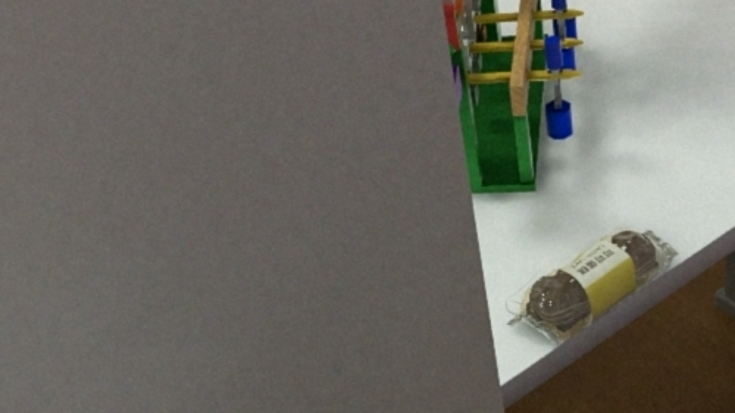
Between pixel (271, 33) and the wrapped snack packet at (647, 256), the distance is 388 mm.
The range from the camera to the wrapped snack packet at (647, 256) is 846 mm.
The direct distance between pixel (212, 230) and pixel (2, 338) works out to 109 mm.
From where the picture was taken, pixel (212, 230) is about 596 mm away.
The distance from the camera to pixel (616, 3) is 1156 mm.
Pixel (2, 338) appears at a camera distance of 554 mm.
